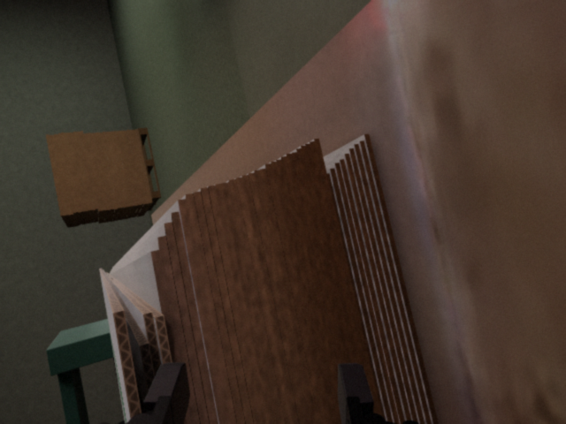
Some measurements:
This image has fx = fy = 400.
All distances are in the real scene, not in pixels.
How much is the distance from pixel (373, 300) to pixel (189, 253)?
15.9 centimetres
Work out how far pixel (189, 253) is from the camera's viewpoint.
22.4 centimetres
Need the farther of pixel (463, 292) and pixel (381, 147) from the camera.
pixel (381, 147)
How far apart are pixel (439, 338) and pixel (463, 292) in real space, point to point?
4.8 centimetres
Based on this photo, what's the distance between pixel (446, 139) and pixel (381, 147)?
6.3 centimetres
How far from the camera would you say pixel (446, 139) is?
26.2 centimetres
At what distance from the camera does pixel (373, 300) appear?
31.4 centimetres
